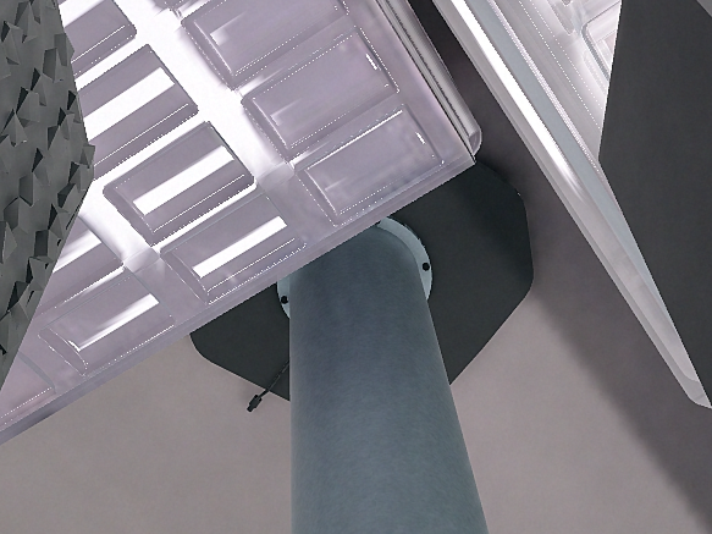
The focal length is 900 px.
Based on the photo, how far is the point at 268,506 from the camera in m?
1.475

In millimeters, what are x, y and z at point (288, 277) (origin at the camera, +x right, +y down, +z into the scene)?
(-91, 15, 1216)

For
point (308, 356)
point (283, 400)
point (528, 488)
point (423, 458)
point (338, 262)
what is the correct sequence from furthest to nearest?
point (528, 488)
point (283, 400)
point (338, 262)
point (308, 356)
point (423, 458)

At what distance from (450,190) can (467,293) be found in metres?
0.162

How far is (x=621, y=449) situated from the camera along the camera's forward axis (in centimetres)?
146.6

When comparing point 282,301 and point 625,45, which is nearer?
point 625,45

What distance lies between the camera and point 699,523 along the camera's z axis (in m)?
1.557

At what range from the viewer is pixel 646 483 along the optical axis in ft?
4.938

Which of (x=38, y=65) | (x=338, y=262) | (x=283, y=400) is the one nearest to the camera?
(x=38, y=65)

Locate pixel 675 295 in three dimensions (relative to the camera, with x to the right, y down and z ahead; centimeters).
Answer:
(2.6, 0.2, 7.4)

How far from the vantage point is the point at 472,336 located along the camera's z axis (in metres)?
1.296

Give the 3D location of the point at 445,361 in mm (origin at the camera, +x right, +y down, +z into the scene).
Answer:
(129, 136, 1314)

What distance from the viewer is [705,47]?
6.6cm

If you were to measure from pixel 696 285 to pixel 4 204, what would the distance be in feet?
0.179

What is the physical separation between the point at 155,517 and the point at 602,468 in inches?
28.81

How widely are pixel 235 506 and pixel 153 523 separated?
0.139 m

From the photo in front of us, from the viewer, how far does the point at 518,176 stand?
122.3cm

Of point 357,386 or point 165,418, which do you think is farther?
point 165,418

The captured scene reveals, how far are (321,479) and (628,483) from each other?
0.874 metres

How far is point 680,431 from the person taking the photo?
145.7 centimetres

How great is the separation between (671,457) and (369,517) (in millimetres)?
915

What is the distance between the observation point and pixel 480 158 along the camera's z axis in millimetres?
1207
